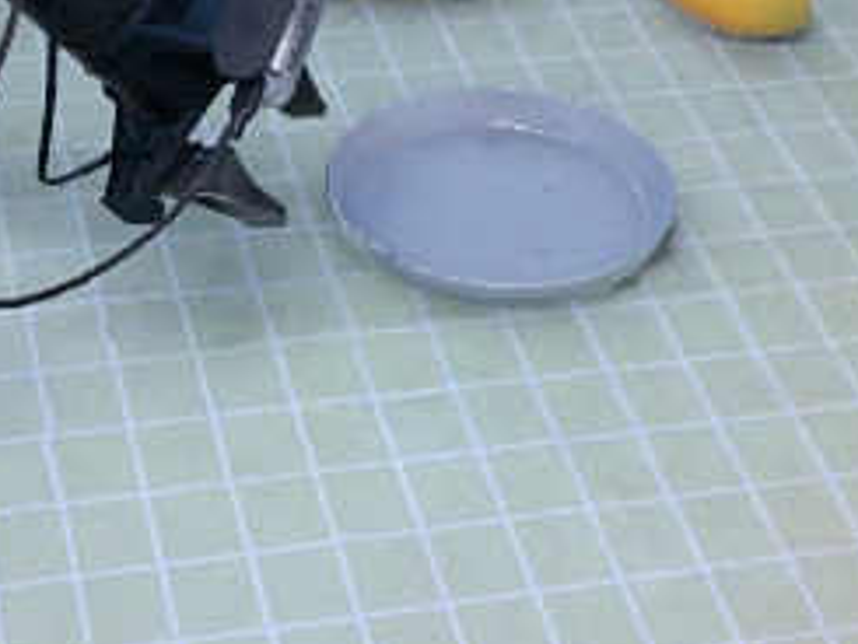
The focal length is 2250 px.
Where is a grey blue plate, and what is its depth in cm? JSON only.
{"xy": [481, 218], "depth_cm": 119.2}
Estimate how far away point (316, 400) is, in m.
1.07
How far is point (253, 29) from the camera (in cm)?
90.2
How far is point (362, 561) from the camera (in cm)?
99.3
